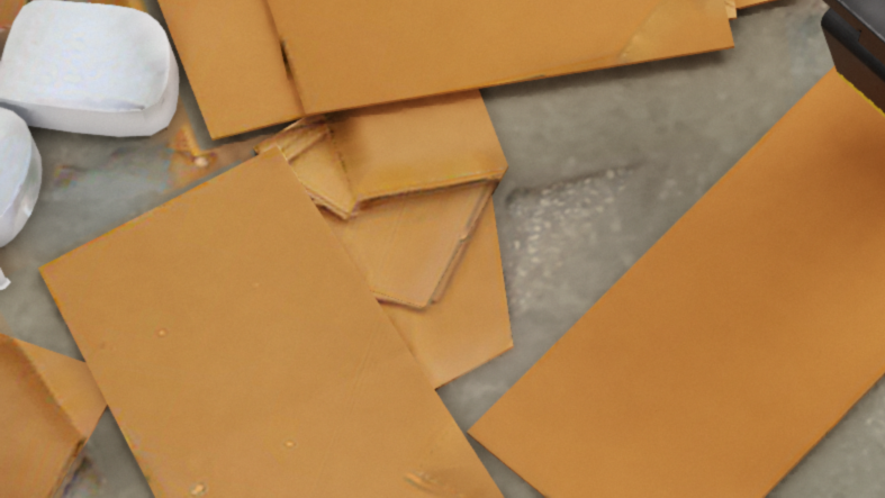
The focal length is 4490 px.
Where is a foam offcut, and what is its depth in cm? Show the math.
Position in the image: (96, 50)
Edge pixels: (84, 133), (96, 3)
Size in the image = sqrt((96 - 84)^2 + (133 - 3)^2) = 131 px
True size ≈ 6.0 cm
Depth = focal length * true size / size in the image = 4490 * 6.0 / 131 = 205.6 cm
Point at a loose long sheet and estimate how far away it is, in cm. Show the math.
Position in the image: (199, 358)
Edge pixels: (132, 453), (390, 321)
Size in the image = sqrt((390 - 132)^2 + (453 - 321)^2) = 290 px
True size ≈ 12.1 cm
Depth = focal length * true size / size in the image = 4490 * 12.1 / 290 = 187.3 cm
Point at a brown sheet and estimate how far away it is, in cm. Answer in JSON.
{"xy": [704, 360], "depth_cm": 187.8}
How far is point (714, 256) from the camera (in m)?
1.908
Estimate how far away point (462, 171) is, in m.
1.948
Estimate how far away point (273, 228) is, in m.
1.941
